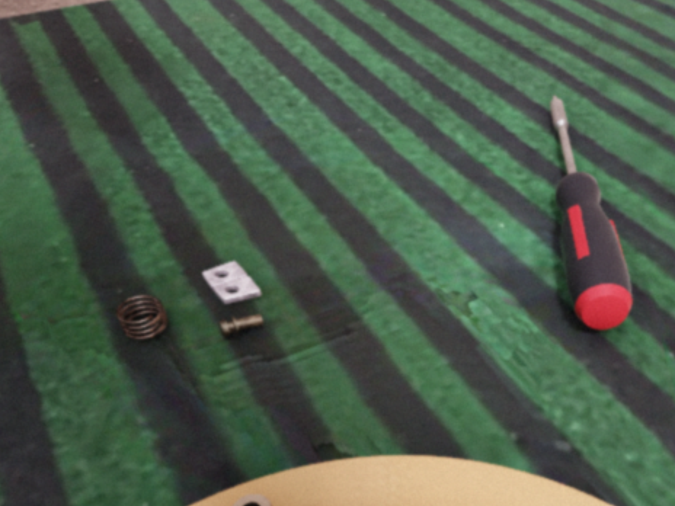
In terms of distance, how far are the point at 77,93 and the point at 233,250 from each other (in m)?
0.206

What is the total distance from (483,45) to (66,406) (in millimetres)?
402

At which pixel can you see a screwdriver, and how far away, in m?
(600, 242), 0.278 m

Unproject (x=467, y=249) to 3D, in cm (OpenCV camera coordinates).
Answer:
(6.9, -0.1, 32.3)

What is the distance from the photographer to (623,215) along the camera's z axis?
1.107ft

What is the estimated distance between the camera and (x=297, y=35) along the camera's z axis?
20.98 inches

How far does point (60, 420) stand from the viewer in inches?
10.12

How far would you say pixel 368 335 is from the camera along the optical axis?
281mm

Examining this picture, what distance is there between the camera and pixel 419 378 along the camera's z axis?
25.9 cm

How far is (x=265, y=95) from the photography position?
1.505 feet

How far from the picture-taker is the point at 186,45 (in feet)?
1.715

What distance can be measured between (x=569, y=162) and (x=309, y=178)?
151 mm

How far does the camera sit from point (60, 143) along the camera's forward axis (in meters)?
0.420

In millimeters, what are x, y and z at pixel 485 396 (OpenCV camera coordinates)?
(62, 60, 249)
